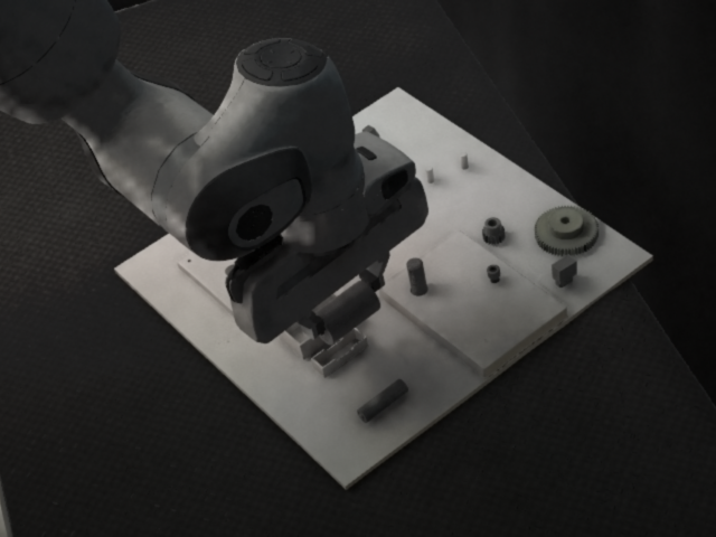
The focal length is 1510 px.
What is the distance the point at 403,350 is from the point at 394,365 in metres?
0.019

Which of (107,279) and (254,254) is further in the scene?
(107,279)

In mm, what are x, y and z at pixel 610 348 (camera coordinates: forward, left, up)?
(1380, -231, -73)

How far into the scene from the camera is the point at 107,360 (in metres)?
1.463

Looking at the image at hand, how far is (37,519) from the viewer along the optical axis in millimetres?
1340

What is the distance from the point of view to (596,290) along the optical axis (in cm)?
142.6

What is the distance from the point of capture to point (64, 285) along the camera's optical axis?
154.4 centimetres

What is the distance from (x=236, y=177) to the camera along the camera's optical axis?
112.8 centimetres

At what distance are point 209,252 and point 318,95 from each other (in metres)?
0.145

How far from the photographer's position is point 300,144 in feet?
3.803

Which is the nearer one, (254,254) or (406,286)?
(254,254)

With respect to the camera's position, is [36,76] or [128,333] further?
[128,333]

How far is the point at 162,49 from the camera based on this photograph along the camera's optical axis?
180.3 cm

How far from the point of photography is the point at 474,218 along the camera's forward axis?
1.517 metres

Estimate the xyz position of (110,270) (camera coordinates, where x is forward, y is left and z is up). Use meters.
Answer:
(1.552, 0.255, -0.002)

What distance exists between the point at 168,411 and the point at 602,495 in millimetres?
411

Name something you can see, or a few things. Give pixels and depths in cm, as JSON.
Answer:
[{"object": "large grey cylinder", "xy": [347, 308], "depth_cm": 135.6}, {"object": "large grey gear", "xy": [582, 233], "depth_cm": 146.7}, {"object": "short grey cylinder", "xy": [418, 270], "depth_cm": 141.2}]

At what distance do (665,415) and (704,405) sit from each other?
3.6cm
